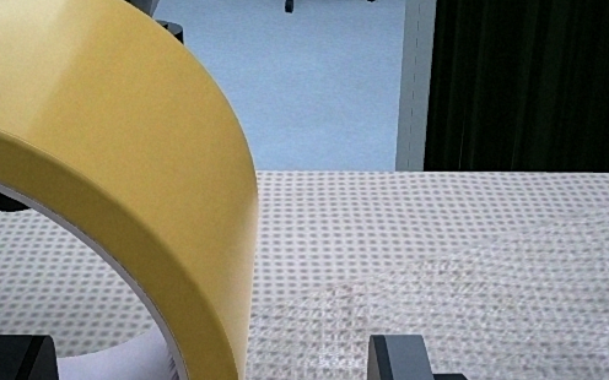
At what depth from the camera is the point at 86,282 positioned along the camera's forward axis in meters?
0.588

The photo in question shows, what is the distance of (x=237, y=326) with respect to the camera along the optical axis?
120 mm

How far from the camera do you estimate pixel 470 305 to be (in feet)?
1.879

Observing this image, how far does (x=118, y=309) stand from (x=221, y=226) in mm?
455

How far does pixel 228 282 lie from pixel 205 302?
11mm

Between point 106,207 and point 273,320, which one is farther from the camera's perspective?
point 273,320

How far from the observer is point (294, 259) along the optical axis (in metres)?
0.617

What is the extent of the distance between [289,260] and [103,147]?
511mm

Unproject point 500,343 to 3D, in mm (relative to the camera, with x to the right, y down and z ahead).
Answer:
(113, 89, 540)

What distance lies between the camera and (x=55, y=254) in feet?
2.026

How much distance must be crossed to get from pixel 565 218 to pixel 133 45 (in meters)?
0.580

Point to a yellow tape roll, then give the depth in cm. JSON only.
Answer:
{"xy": [127, 128], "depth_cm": 11.5}

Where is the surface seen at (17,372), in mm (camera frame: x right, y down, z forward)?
(-36, 23, 115)

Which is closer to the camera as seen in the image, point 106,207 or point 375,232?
point 106,207

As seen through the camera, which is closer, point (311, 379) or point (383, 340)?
point (383, 340)

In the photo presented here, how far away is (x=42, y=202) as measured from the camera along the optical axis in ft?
0.336

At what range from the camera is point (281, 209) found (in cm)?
67.7

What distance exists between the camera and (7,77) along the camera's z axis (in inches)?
4.25
